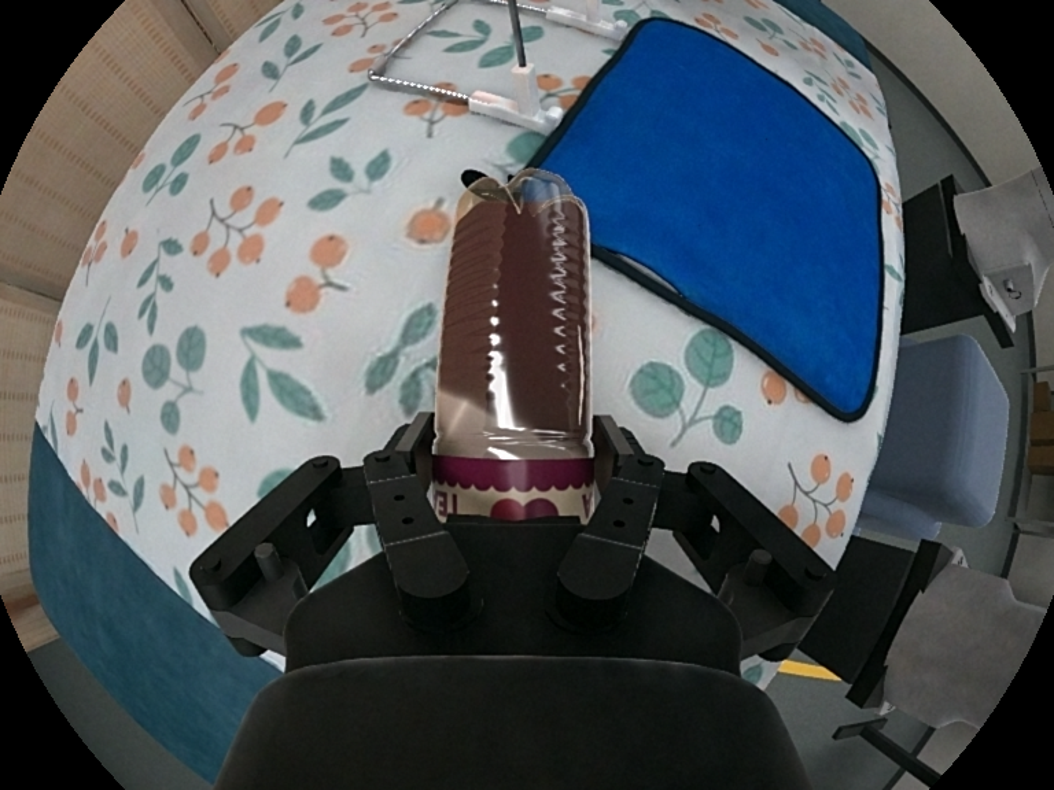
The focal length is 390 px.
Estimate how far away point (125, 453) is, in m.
0.172
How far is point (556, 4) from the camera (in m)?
0.222
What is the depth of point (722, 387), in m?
0.205
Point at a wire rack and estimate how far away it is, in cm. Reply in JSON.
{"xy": [524, 104], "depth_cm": 18.8}
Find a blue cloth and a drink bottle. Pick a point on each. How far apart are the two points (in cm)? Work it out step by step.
Blue cloth: pixel (711, 192), depth ≈ 21.0 cm
Drink bottle: pixel (527, 425), depth ≈ 12.2 cm
Gap across the image ≈ 18.6 cm
Depth gap = 21.0 - 12.2 = 8.8 cm
Straight-line distance = √(gap across the image² + depth gap²) = √(18.6² + 8.8²) = 20.6 cm
